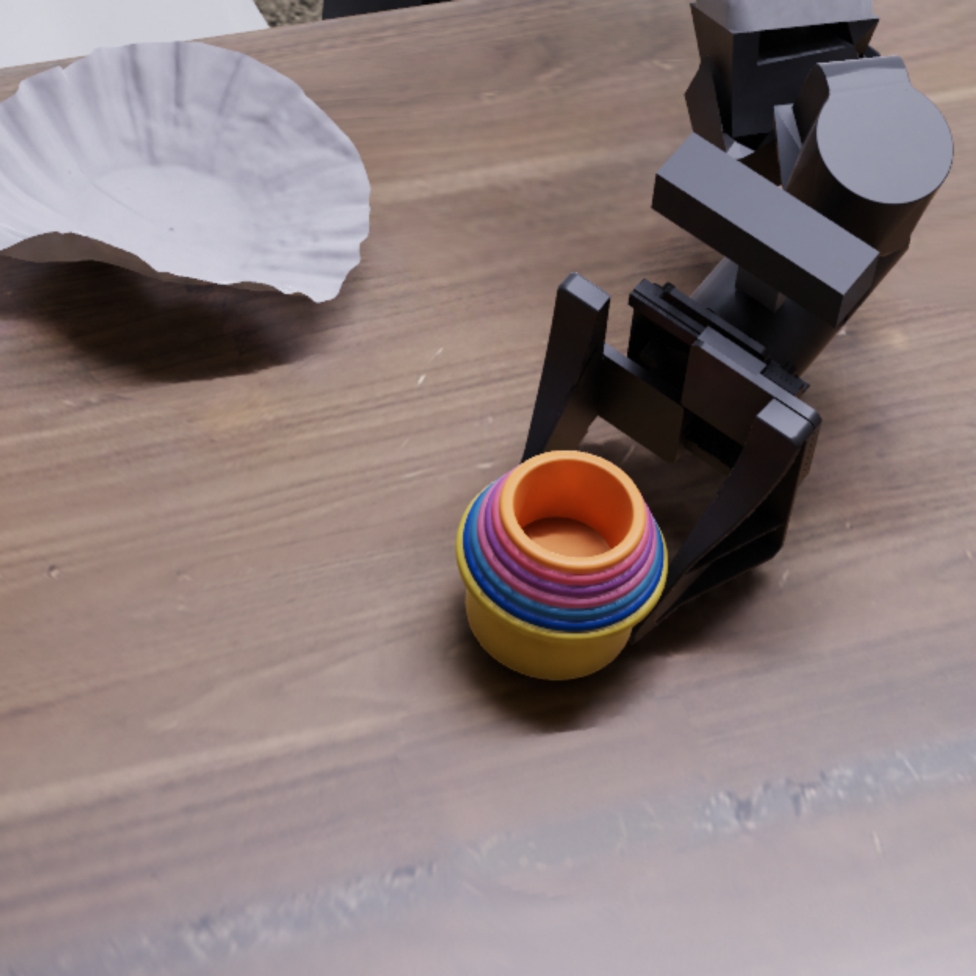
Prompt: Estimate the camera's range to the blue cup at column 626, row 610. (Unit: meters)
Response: 1.35

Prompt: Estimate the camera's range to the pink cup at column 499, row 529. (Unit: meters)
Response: 1.34

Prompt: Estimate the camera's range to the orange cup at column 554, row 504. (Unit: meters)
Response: 1.38

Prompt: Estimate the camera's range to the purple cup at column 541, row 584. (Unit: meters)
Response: 1.33

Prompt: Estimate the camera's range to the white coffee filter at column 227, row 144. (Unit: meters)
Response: 1.52

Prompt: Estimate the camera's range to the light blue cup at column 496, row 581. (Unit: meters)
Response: 1.34

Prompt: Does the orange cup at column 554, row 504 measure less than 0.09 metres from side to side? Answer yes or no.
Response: Yes.

